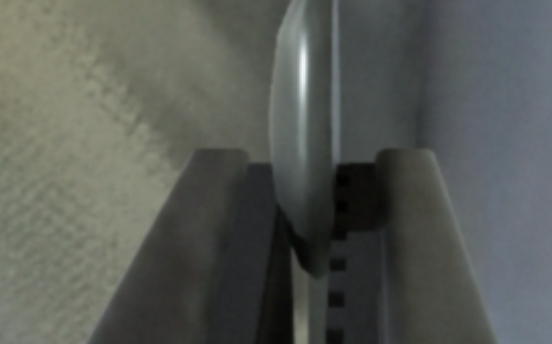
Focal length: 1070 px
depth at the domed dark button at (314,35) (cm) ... 7.0
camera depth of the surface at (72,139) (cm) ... 17.7
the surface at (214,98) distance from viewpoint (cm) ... 18.6
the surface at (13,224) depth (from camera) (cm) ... 17.7
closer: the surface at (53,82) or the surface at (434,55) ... surface at (53,82)
